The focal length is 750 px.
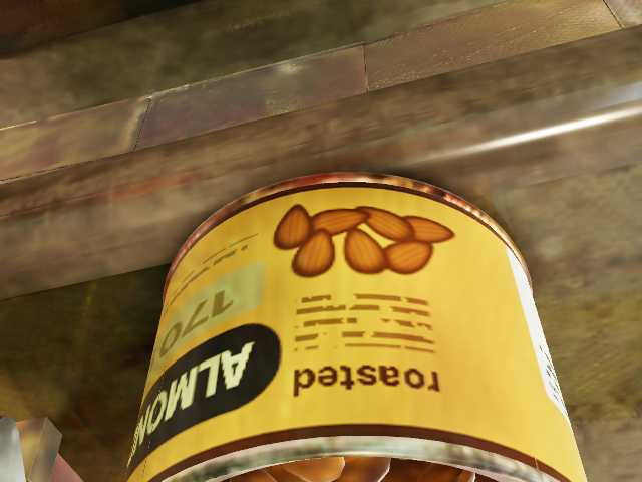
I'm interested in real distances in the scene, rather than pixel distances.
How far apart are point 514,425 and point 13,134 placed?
0.292 m

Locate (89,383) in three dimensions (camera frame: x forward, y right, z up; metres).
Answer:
(0.190, -0.059, -0.036)

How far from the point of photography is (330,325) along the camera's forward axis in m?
0.115

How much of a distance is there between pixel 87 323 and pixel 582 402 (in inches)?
4.99

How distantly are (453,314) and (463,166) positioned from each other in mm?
39

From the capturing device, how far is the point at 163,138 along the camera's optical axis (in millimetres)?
298

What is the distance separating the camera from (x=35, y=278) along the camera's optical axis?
167 mm

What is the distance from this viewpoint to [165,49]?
1.043 ft

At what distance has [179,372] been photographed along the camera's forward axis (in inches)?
4.87

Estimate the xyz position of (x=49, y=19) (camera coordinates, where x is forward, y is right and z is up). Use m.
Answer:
(0.303, -0.110, 0.090)

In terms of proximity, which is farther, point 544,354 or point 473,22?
point 473,22

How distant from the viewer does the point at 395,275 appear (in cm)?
12.4

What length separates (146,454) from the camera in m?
0.117

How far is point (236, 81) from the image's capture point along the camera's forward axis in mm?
318

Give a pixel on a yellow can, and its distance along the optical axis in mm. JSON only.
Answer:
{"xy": [356, 304], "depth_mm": 118}

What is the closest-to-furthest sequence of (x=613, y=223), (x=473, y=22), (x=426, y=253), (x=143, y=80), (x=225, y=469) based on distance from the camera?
1. (x=225, y=469)
2. (x=426, y=253)
3. (x=613, y=223)
4. (x=473, y=22)
5. (x=143, y=80)

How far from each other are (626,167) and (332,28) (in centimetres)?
18.9

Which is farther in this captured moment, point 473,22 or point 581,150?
point 473,22
